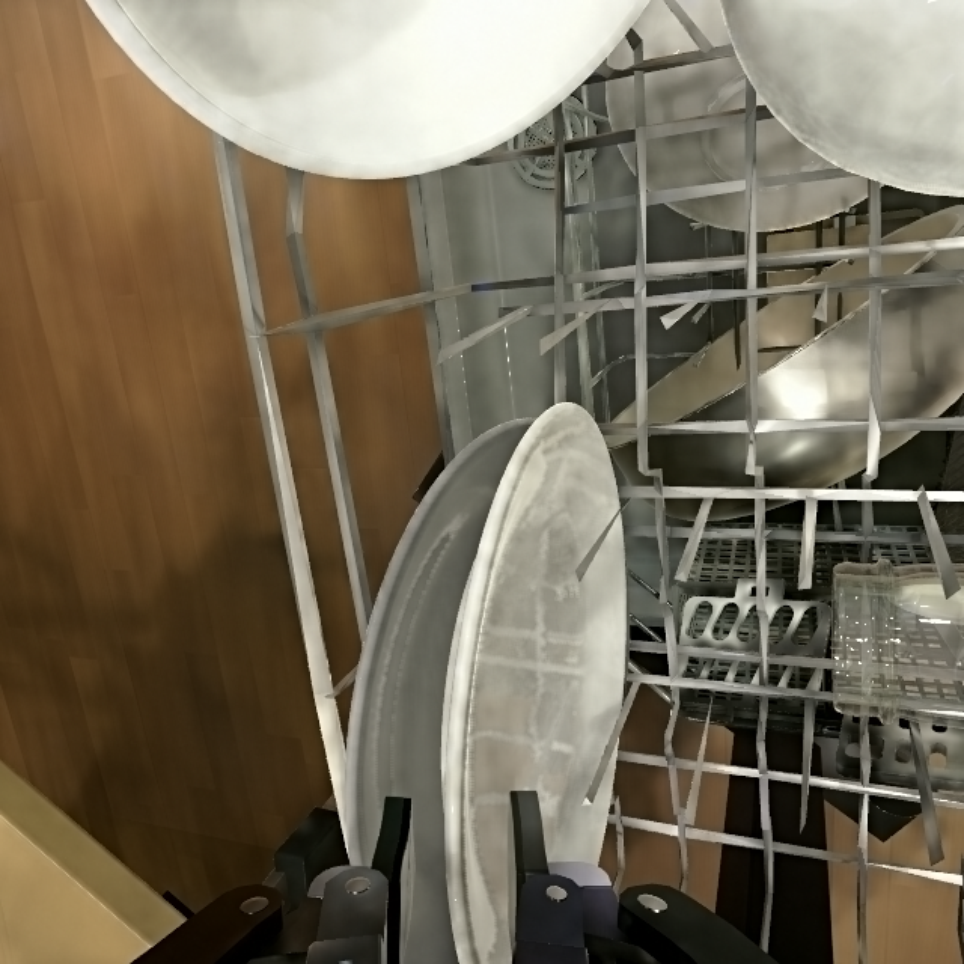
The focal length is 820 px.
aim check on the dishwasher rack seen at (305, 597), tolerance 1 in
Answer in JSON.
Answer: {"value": false}
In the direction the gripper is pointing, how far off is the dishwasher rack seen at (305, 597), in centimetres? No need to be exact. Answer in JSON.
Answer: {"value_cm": 5}
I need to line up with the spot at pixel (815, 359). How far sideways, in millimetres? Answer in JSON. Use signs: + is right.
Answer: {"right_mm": 170}
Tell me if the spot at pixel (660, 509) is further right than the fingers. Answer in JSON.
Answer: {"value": true}
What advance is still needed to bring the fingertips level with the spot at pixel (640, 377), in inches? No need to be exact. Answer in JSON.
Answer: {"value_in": 5}
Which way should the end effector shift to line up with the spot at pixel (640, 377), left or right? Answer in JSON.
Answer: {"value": "right"}
